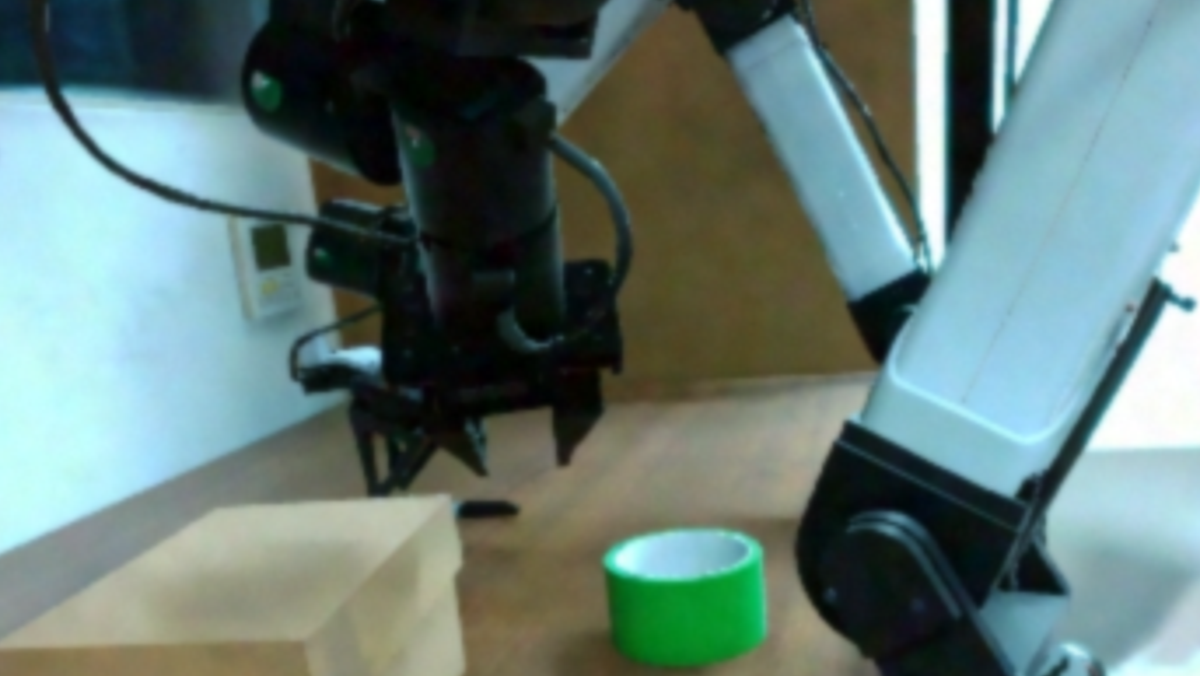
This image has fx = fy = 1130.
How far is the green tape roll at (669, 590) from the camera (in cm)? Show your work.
Real size ≈ 8.4 cm
Edges: (608, 597), (761, 597)
Size in pixels = 761 - 608 = 153 px
Depth = focal length × real size / size in pixels = 1130 × 8.4 / 153 = 62.0 cm
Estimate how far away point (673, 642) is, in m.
0.607
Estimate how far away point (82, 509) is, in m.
1.055
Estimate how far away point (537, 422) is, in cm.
129.0
